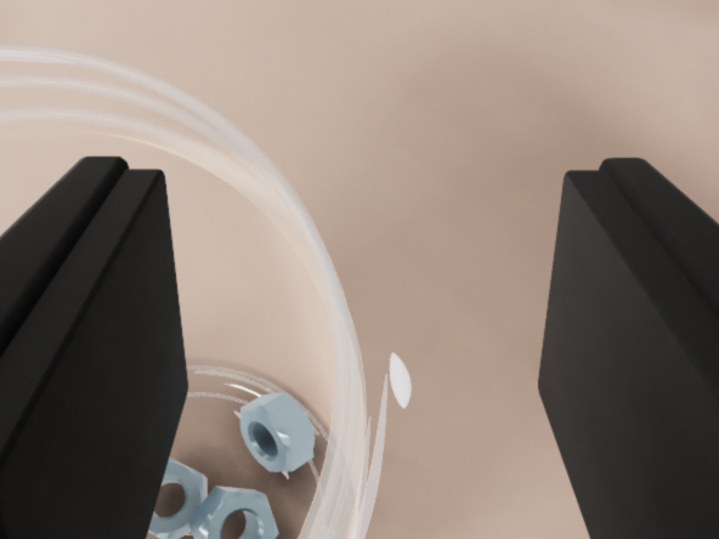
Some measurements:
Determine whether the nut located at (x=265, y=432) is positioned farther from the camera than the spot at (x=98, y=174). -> Yes.
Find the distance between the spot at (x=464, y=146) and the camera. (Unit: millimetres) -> 256 millimetres from the camera.
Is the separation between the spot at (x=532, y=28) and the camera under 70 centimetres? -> Yes.
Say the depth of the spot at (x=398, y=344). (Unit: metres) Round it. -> Roughly 0.23 metres from the viewpoint.
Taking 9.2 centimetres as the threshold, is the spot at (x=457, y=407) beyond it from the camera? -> Yes.
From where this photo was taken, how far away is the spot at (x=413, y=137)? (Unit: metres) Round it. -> Estimated at 0.26 metres.
